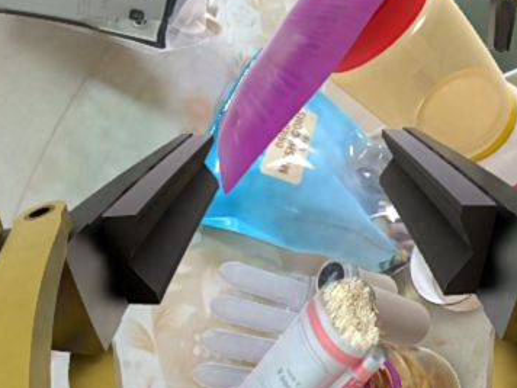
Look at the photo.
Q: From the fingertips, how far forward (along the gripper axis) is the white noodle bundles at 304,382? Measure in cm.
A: roughly 6cm
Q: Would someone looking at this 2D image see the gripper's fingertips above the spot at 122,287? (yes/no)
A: yes
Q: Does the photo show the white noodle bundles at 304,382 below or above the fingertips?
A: below
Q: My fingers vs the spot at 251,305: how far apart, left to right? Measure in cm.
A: 6cm left
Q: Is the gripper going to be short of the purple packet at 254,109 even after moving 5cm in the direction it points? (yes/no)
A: yes
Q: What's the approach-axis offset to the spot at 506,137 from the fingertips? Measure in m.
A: roughly 0.18m
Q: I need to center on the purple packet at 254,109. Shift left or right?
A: left
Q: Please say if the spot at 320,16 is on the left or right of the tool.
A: right
